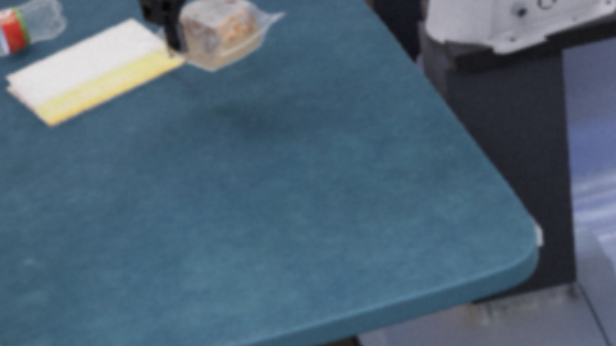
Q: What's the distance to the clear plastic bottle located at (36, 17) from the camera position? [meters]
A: 1.8 m
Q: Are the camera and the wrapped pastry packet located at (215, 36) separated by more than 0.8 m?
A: yes
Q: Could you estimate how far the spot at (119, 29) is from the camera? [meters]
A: 1.8 m
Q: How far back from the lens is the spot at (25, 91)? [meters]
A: 1.7 m
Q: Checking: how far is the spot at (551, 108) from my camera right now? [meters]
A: 1.6 m
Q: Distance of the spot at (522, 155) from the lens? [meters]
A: 1.7 m
